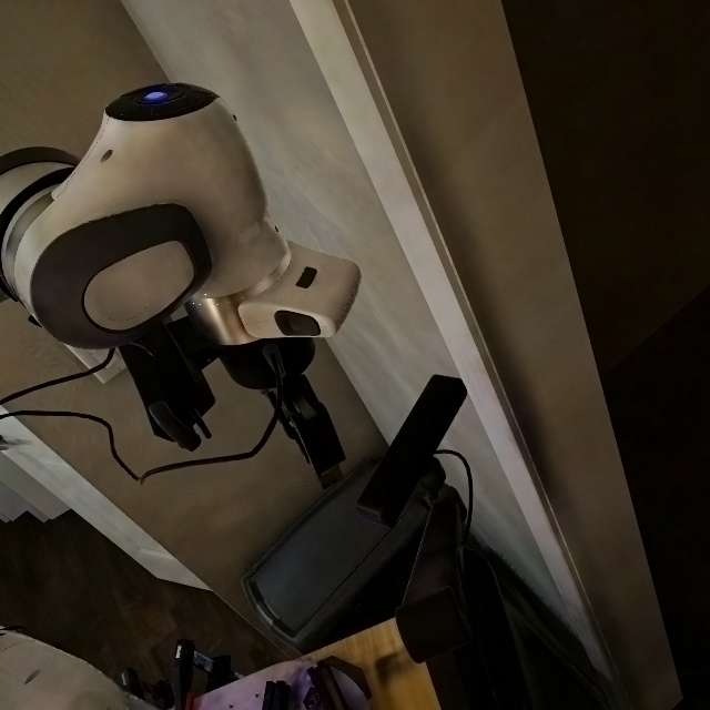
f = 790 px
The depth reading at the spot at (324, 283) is fifty-six centimetres.
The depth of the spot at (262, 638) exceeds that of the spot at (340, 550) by sixty-six centimetres.
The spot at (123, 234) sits forty-seven centimetres from the camera.
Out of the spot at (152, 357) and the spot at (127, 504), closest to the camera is the spot at (152, 357).
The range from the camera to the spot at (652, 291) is two hundred forty-four centimetres.
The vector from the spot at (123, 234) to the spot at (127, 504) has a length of one hundred twenty centimetres.
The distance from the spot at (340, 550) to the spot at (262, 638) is eighty-two centimetres.
